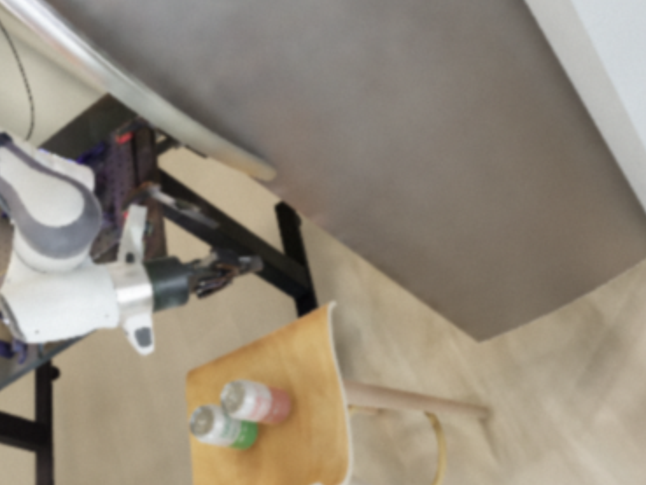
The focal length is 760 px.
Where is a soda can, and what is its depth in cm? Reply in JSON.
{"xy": [212, 419], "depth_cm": 127.9}
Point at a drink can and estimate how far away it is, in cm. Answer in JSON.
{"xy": [235, 401], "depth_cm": 126.3}
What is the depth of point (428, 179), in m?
1.222
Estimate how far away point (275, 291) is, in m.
2.298
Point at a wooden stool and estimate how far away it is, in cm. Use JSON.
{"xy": [252, 482], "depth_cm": 133.4}
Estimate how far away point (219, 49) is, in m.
0.938
